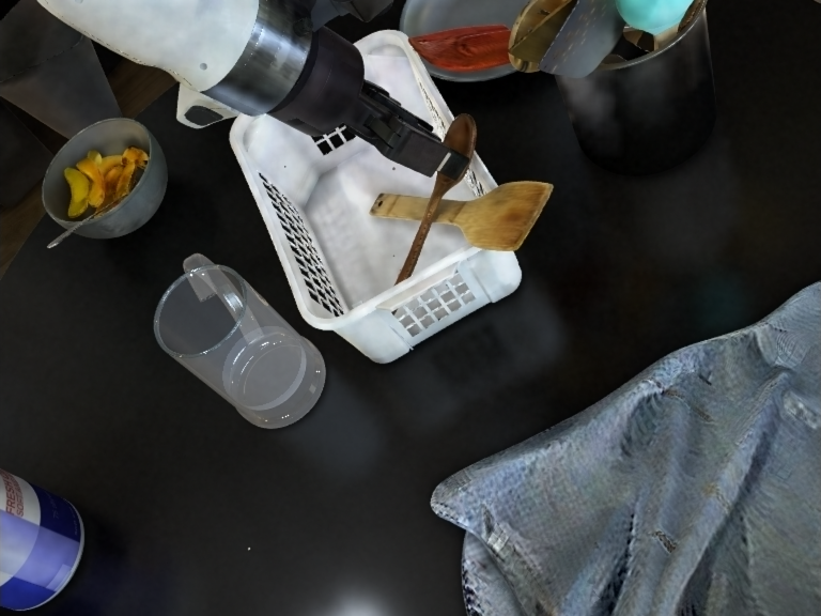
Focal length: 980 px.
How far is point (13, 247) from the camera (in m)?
2.312
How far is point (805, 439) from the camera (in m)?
0.728
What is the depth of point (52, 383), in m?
1.031
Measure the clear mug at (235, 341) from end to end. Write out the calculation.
Physical size ≈ 16.9 cm
Edges: (170, 286), (313, 406)
Size in the image = √((313 − 170)² + (406 − 286)²) = 187 px
